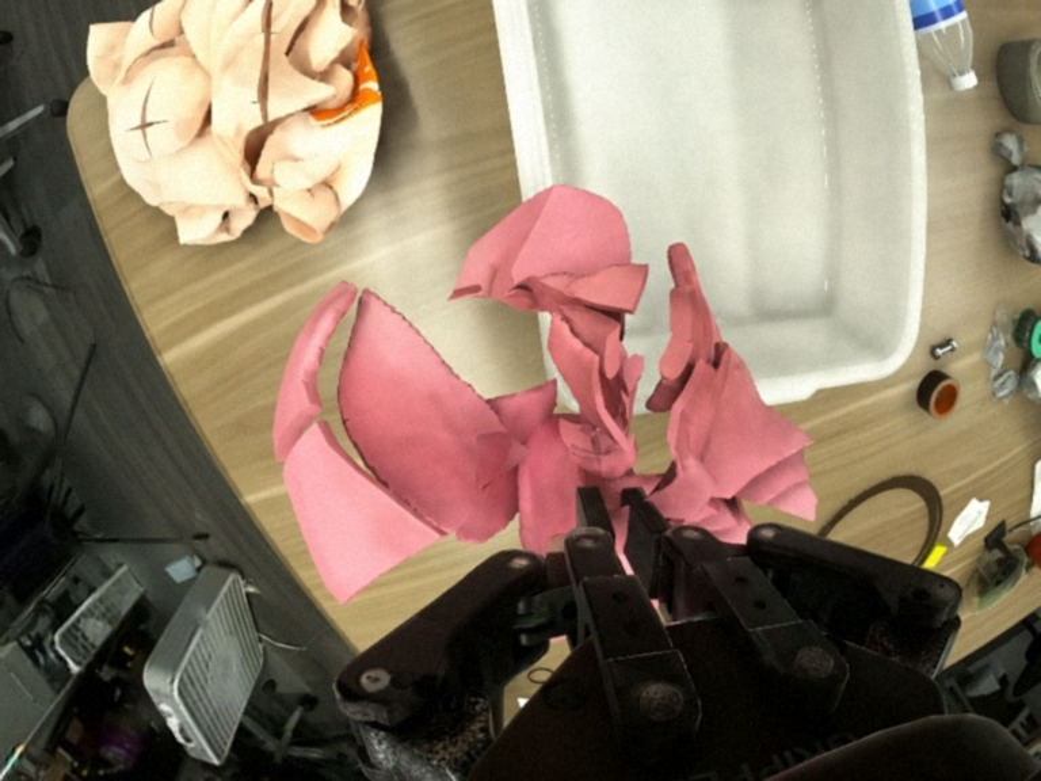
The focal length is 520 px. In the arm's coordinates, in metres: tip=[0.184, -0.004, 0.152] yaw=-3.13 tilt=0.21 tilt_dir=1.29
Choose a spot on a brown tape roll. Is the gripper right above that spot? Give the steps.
Brown tape roll: pixel (927, 388)
Going straight down, the gripper lands at: (568, 347)
Gap right in the picture ≈ 0.362 m
Gap up in the picture ≈ -0.074 m
Picture right, in the arm's axes = (cos(yaw), sin(yaw)) = (cos(-3.13), sin(-3.13)) = (-1.000, -0.012)
Picture up, in the arm's axes = (-sin(yaw), cos(yaw)) = (0.012, -1.000)
Move = gap right · picture right + gap up · picture up = 0.362 · (-1.000, -0.012) + (-0.074) · (0.012, -1.000) = (-0.363, 0.070) m
New position = tip + move = (0.184, -0.004) + (-0.363, 0.070) = (-0.179, 0.066) m
Length of the move = √((-0.363)² + 0.070²) = 0.370 m
Lined up (within 0.02 m)? 0.370 ≥ 0.02, so no
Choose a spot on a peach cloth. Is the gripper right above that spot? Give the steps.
Peach cloth: pixel (224, 119)
Going straight down, the gripper lands at: (568, 347)
Gap right in the picture ≈ -0.199 m
Gap up in the picture ≈ 0.165 m
Picture right, in the arm's axes = (cos(yaw), sin(yaw)) = (cos(-3.13), sin(-3.13)) = (-1.000, -0.012)
Picture up, in the arm's axes = (-sin(yaw), cos(yaw)) = (0.012, -1.000)
Move = gap right · picture right + gap up · picture up = -0.199 · (-1.000, -0.012) + 0.165 · (0.012, -1.000) = (0.201, -0.163) m
New position = tip + move = (0.184, -0.004) + (0.201, -0.163) = (0.385, -0.167) m
Length of the move = √(0.201² + (-0.163)²) = 0.259 m
Lined up (within 0.02 m)? 0.259 ≥ 0.02, so no
